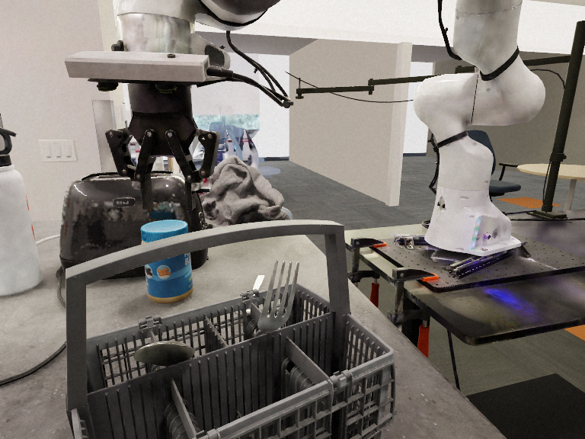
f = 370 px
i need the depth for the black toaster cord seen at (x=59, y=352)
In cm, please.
About 46.6 cm.
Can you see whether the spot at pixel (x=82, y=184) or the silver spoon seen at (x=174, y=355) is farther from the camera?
It's the spot at pixel (x=82, y=184).
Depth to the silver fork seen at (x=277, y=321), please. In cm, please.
Around 29.4 cm.
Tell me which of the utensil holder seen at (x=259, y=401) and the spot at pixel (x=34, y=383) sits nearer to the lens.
Looks like the utensil holder seen at (x=259, y=401).
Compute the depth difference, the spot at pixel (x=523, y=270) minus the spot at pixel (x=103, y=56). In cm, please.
The spot at pixel (x=523, y=270) is 46.9 cm farther back.
